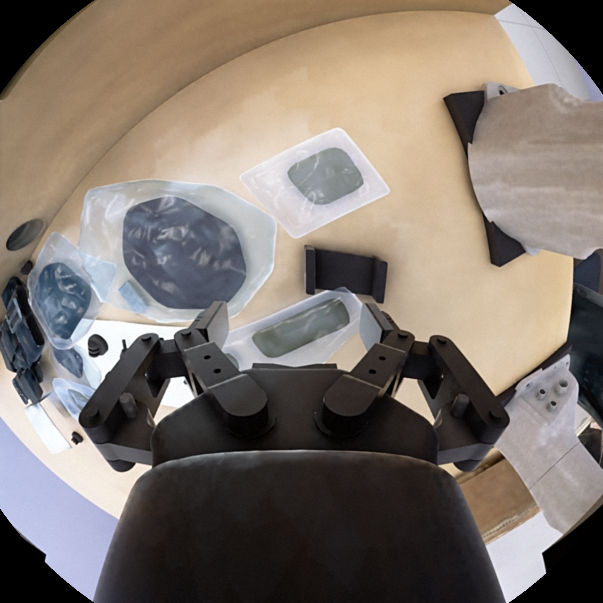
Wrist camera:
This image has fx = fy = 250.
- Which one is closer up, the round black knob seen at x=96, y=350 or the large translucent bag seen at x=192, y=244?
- The large translucent bag.
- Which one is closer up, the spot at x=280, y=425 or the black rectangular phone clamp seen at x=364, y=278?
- The spot at x=280, y=425.
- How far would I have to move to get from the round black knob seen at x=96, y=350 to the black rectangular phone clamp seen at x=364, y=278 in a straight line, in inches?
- About 11.4in.
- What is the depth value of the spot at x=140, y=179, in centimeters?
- About 16.9cm.
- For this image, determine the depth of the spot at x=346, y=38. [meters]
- About 0.128m.
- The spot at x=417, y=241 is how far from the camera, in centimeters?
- About 20.1cm.
